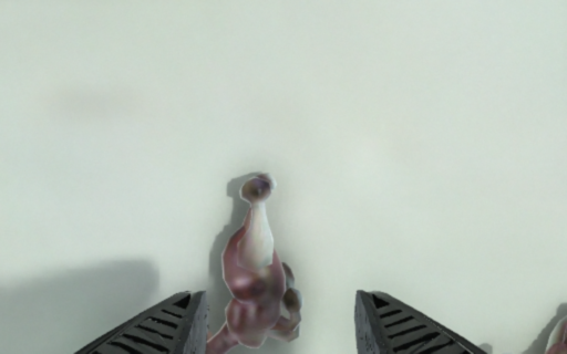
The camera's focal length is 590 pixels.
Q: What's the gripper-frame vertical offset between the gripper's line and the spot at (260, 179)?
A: 0.015 metres up
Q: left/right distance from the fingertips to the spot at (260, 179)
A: 0.005 metres to the left
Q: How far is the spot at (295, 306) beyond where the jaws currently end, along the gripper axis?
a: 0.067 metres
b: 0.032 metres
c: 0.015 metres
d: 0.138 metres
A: c
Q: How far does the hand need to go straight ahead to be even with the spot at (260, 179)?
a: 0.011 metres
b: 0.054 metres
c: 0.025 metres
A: c
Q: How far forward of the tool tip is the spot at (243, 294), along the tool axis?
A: 0.014 metres
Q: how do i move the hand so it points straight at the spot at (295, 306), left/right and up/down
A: 0.003 metres to the right, then 0.015 metres down
